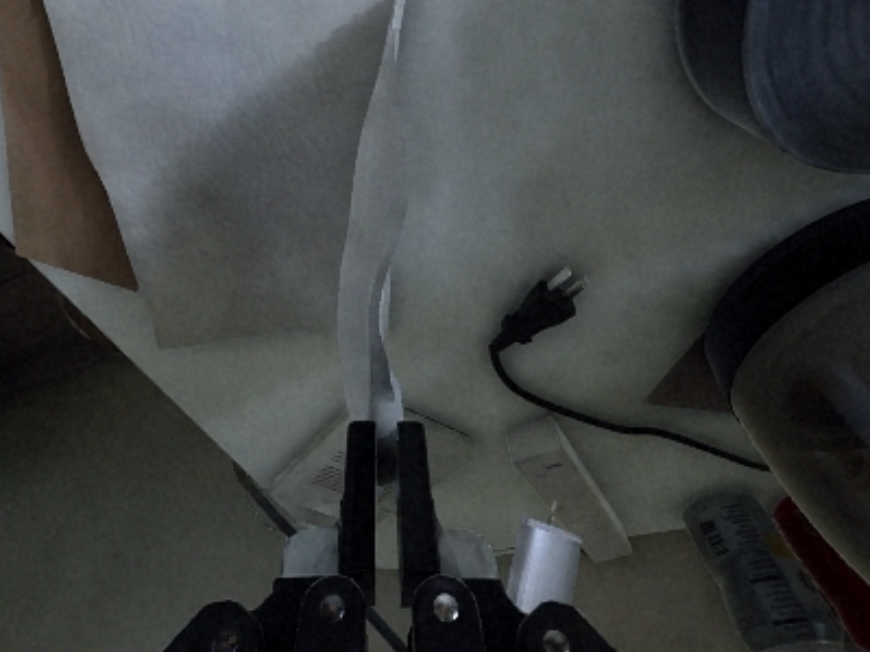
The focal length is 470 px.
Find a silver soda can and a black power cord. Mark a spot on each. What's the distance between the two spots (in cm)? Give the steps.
Silver soda can: at (790, 618), depth ~ 34.1 cm
Black power cord: at (552, 299), depth ~ 25.4 cm
Difference in the image plane ~ 30.7 cm
Depth difference = 34.1 - 25.4 = 8.7 cm
Distance = sqrt(difference in the image plane**2 + depth difference**2) = sqrt(30.7**2 + 8.7**2) = 31.9 cm
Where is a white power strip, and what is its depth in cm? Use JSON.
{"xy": [585, 517], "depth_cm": 39.2}
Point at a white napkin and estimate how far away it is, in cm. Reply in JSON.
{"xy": [271, 112], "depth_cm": 19.4}
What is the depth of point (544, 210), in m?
0.238
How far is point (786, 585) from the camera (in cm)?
35.6
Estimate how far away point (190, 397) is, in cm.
33.8
